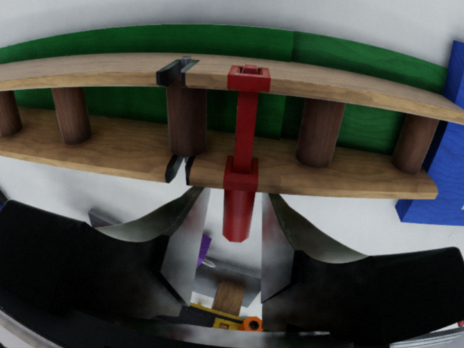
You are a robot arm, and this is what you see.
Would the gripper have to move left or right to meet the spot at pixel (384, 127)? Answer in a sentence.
The spot at pixel (384, 127) lies to the gripper's right.

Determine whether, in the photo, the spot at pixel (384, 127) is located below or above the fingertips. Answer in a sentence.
In the photo, the spot at pixel (384, 127) is above the fingertips.

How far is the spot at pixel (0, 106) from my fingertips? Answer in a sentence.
Measured at the fingertips, my distance to the spot at pixel (0, 106) is 17 cm.

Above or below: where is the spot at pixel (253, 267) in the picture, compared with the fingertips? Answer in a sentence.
In the picture, the spot at pixel (253, 267) is below the fingertips.

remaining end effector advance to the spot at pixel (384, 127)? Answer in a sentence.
For the fingertips to be even with the spot at pixel (384, 127), the arm must advance 3 cm.

